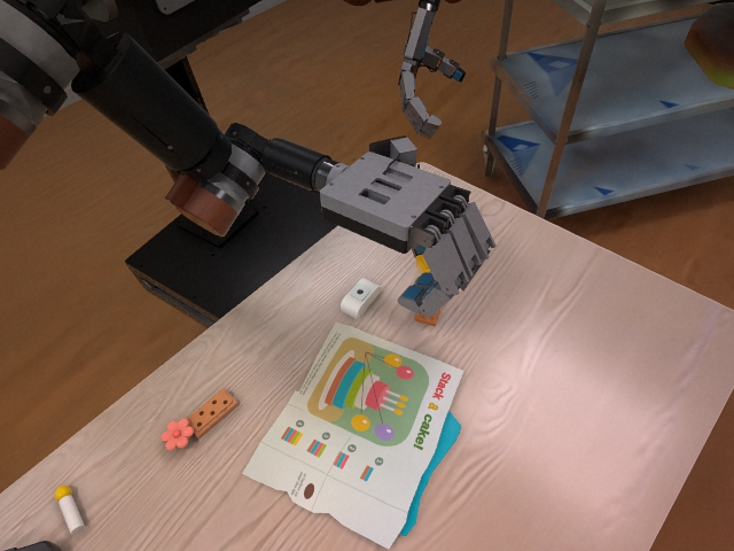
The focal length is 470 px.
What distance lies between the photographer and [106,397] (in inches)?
58.97

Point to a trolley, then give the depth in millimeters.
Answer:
(611, 107), 1402 millimeters

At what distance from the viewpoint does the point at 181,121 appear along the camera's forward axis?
0.496 meters

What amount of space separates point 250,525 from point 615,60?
1723 mm

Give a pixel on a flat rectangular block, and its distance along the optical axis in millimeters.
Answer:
(221, 404), 622 millimeters

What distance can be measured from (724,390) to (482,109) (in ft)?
6.497

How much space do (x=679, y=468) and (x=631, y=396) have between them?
91mm

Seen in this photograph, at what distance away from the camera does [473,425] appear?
588 mm

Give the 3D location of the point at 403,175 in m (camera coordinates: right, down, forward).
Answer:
(0.042, -0.117, 0.548)

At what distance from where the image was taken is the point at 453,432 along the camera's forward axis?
58.2 centimetres

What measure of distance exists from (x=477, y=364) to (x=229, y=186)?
0.397 metres

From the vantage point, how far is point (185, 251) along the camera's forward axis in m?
1.341

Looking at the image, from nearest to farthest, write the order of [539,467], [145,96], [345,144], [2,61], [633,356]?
[2,61]
[145,96]
[539,467]
[633,356]
[345,144]

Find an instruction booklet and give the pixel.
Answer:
[357, 432]

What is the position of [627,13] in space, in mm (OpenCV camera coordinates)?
(604, -607, 1092)

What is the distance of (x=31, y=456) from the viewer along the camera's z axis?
1397 mm

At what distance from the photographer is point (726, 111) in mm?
1820

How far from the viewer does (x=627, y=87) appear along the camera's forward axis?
145.8cm

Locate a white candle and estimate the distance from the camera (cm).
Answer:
(67, 509), 55.3 cm

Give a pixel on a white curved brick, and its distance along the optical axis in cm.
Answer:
(360,300), 69.8 cm

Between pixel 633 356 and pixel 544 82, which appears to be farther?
pixel 544 82

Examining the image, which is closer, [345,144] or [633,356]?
[633,356]
